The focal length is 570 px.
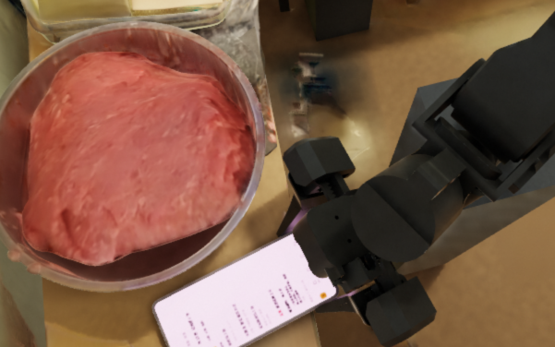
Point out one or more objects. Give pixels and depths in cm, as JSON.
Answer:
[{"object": "ground meat", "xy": [128, 125], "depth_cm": 50.3}]

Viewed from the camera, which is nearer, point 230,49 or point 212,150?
point 212,150

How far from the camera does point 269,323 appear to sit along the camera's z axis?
531 mm

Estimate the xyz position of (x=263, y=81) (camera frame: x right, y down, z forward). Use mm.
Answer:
(-14, -99, 607)

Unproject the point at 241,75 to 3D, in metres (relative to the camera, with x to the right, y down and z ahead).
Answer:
(-0.032, -0.090, 0.521)

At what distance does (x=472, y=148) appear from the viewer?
37.1 centimetres

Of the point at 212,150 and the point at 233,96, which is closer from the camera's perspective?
the point at 212,150

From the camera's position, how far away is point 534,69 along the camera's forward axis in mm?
346

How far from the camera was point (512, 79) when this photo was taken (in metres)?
0.354

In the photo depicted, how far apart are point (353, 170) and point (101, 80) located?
0.248 metres

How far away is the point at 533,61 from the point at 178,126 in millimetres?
291

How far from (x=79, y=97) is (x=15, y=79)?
0.200 ft

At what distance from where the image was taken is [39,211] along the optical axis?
495 millimetres

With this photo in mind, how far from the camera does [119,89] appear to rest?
534 mm

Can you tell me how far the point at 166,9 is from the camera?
60.1 cm

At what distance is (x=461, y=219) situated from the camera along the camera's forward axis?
2.035ft

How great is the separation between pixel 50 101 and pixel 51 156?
0.227 ft

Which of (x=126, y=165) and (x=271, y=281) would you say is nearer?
(x=126, y=165)
